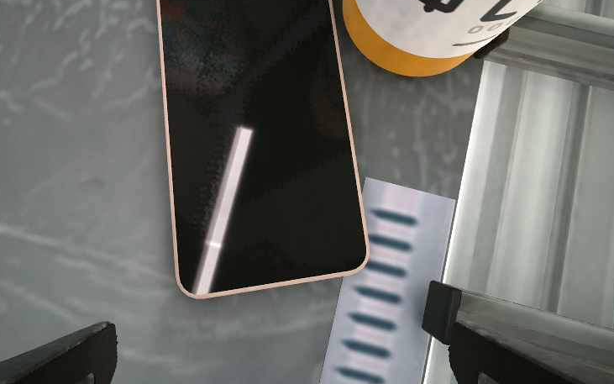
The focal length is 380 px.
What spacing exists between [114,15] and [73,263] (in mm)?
111

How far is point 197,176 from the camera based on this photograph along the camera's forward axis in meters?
0.153

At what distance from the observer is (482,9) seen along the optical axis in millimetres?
114

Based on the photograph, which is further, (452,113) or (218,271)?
(452,113)

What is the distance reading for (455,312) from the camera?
150 mm

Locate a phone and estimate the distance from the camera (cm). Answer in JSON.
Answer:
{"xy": [249, 157], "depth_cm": 15.5}

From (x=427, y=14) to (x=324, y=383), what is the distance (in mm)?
141

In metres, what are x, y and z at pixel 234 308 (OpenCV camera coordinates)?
(-0.030, 0.048, 0.160)

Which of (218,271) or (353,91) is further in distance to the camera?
(353,91)

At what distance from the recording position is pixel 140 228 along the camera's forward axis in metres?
0.157

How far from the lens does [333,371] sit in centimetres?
16.2

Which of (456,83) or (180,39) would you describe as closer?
(180,39)

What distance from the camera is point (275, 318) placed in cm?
16.2

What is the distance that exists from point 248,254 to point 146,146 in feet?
0.211

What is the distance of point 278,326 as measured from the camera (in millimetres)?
162

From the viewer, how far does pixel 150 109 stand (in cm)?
16.1

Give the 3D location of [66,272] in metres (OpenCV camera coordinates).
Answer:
(-0.100, 0.034, 0.153)

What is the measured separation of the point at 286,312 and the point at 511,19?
0.132 m
